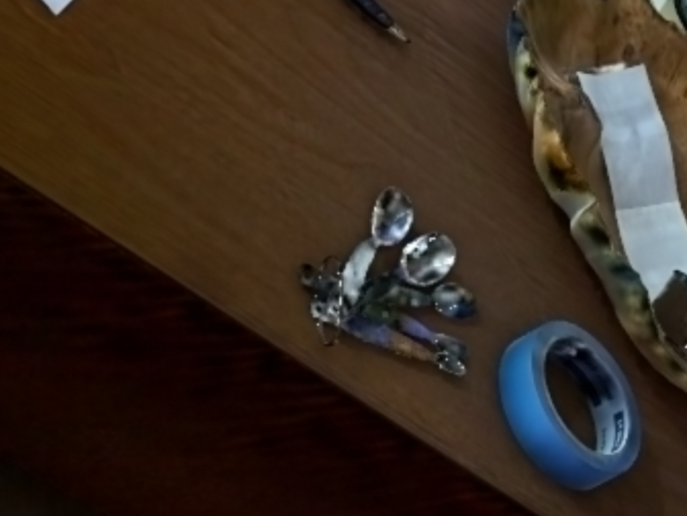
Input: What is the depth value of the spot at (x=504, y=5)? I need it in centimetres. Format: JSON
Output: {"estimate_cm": 146}
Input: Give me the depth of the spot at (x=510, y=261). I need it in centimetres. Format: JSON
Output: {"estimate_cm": 133}
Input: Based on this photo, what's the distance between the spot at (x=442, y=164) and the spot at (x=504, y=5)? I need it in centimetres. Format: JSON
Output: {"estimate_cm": 18}
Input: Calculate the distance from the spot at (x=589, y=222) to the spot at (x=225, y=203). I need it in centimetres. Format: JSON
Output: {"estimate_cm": 27}
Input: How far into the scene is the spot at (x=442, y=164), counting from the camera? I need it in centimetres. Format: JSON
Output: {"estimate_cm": 133}
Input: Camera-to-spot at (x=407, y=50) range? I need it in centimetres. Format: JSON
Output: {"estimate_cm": 135}
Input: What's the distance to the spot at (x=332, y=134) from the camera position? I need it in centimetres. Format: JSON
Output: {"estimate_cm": 126}
